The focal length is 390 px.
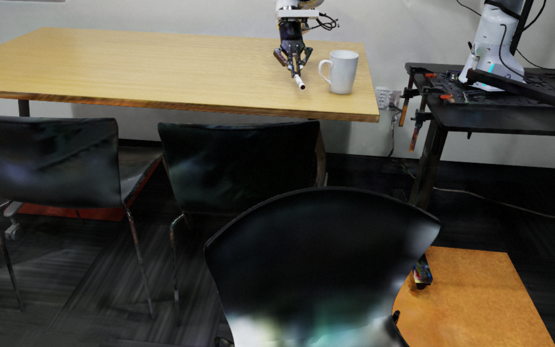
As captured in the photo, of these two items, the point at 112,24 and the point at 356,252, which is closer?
the point at 356,252

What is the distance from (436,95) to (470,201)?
97.9 centimetres

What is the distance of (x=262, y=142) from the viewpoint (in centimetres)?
106.6

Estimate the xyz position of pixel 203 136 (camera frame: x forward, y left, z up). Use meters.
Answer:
(1.046, 0.197, 0.099)

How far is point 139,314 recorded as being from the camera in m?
1.484

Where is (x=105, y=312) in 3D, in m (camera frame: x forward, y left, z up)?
(1.491, 0.654, -0.530)

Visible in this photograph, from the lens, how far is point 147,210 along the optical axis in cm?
199.9

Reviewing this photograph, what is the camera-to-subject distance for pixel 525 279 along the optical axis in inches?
65.10

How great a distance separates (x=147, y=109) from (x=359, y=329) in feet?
5.929

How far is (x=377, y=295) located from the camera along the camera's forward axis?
92.9 centimetres

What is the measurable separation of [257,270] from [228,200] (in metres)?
0.399

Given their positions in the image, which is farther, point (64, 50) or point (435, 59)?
point (435, 59)

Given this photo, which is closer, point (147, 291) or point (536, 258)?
point (147, 291)

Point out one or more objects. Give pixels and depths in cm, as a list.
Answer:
- chair (251, 169): 112.7 cm
- white mug (338, 59): 120.6 cm

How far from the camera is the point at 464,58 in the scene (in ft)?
6.317

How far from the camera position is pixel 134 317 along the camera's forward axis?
1.476 m

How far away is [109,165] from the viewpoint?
3.850 feet

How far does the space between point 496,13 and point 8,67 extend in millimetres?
1699
